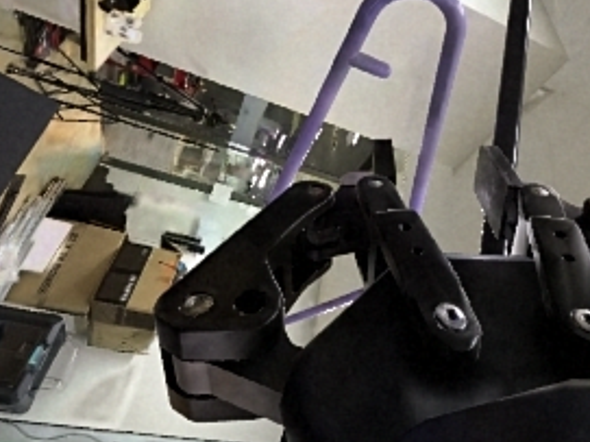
Question: Measure the straight-line distance from the purple clothes hanger @ x=360, y=33 to the surface at x=203, y=321. Use inches. Format: JSON
Answer: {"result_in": 3.9}

Question: whats closer to the camera the purple clothes hanger @ x=360, y=33 or the surface at x=310, y=425
Format: JSON
Answer: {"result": "surface at x=310, y=425"}

Question: Could you work out the distance between the surface at x=295, y=382 and the surface at x=477, y=401, in inches? Format: JSON
Answer: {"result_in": 1.2}

Question: Which one is closer to the lens, the surface at x=7, y=127 or the surface at x=203, y=321, in this image? Format: JSON
Answer: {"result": "surface at x=203, y=321"}

Question: Report the depth value at the surface at x=273, y=336. Use inches. Format: JSON
Answer: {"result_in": 3.4}

